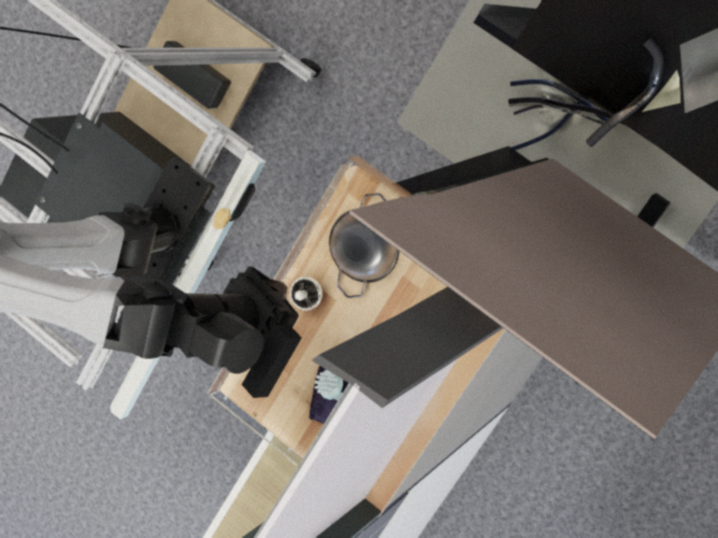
How much is the distance from the white mushroom seen at column 304, row 292 to the point at column 189, row 333? A rough figure will do. Use a full sentence.

The white mushroom seen at column 304, row 292 and the point at column 189, row 333 sit about 1 foot from each other.

How far from the point at column 323, row 121 is the point at column 710, row 422? A rough figure will do. Use a full sentence.

As the crow flies, the point at column 710, row 422 to the point at column 323, row 121 is 3 feet.

Which of the white mushroom seen at column 304, row 292 and the point at column 710, row 422 is at the greater distance from the camera? Use a full sentence.

Looking at the white mushroom seen at column 304, row 292 and the point at column 710, row 422, the one further back is the point at column 710, row 422.

From where this photo was taken, how far away is the silver metal pan seen at column 372, row 255? A rough figure will do. Use a full sentence.

Measured from the camera, the silver metal pan seen at column 372, row 255 is 5 feet away.

By what amount is the point at column 323, row 121 deeper than the point at column 189, row 333? A rough figure will do. Use a full sentence.

The extra depth of the point at column 323, row 121 over the point at column 189, row 333 is 3 feet.

